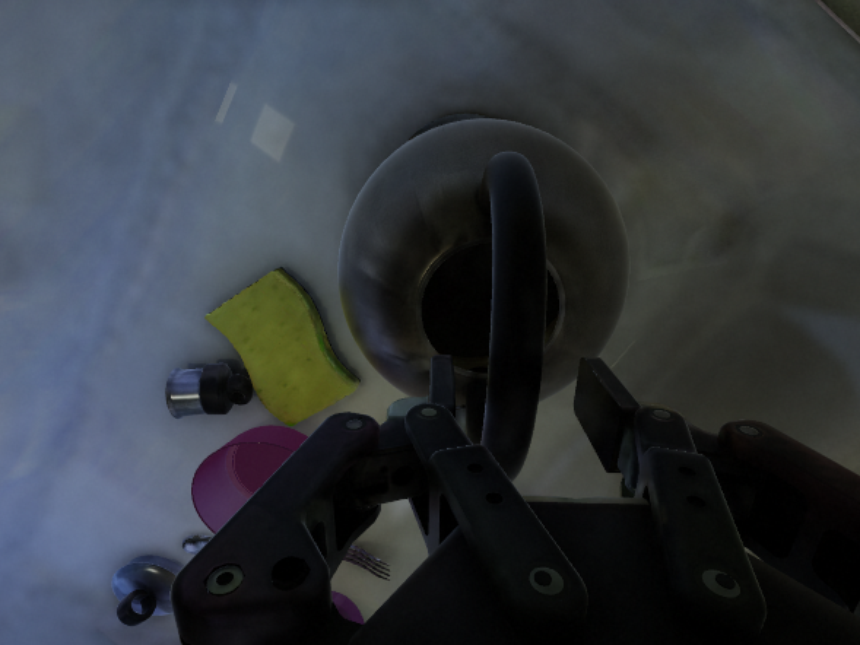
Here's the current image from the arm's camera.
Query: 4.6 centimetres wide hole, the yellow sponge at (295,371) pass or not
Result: No.
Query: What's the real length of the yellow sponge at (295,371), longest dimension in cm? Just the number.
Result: 11.5
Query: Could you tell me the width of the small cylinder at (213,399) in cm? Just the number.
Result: 4.0
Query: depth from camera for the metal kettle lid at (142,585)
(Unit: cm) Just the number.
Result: 48.4
